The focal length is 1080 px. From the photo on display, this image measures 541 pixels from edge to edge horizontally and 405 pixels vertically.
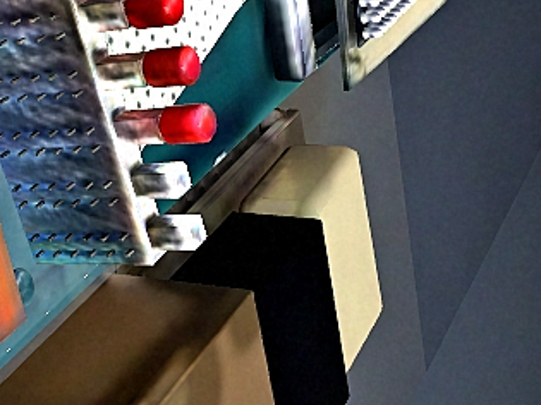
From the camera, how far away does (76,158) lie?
0.277 m

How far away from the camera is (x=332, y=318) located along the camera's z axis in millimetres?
1853

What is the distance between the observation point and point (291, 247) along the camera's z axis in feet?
5.636

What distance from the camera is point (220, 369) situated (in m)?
1.321

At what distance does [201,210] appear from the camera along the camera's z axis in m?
1.778

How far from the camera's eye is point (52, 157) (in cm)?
28.0

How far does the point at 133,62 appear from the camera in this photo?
257mm

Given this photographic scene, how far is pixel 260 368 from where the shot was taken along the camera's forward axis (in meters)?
1.416

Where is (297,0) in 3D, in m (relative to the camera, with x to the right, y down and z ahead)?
(0.012, -0.088, 0.467)

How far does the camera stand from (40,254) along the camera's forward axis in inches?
11.65

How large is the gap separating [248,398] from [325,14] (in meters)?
0.929

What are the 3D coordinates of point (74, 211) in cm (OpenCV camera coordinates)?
(-5.2, 0.2, 28.6)

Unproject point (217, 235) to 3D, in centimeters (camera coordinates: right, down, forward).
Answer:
(-8.8, 5.4, 179.2)
